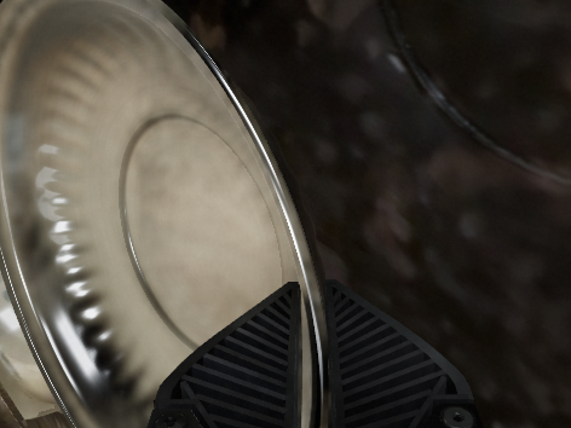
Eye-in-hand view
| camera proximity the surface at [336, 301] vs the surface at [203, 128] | surface at [336, 301] |
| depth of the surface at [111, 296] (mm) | 228 |
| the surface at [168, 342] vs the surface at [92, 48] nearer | surface at [92, 48] |
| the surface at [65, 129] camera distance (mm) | 208 |
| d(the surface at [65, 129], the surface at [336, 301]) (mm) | 134 |
